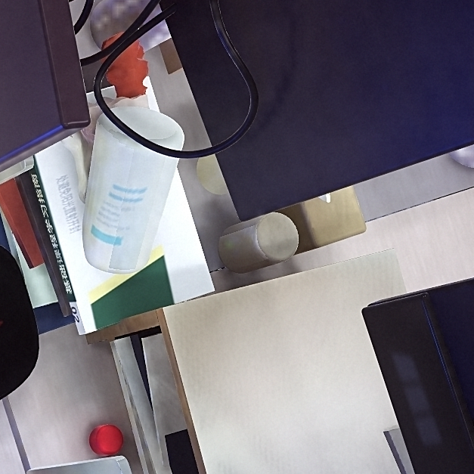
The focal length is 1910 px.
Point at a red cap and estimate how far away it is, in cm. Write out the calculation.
Pixel: (103, 435)
Edge pixels: (89, 440), (123, 440)
Size in pixels = 123 - 89 = 34 px
True size ≈ 2.4 cm
Depth = focal length * true size / size in pixels = 1910 * 2.4 / 34 = 134.8 cm
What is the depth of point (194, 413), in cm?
129.0
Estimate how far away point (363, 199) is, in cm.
153.4
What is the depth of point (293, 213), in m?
1.46
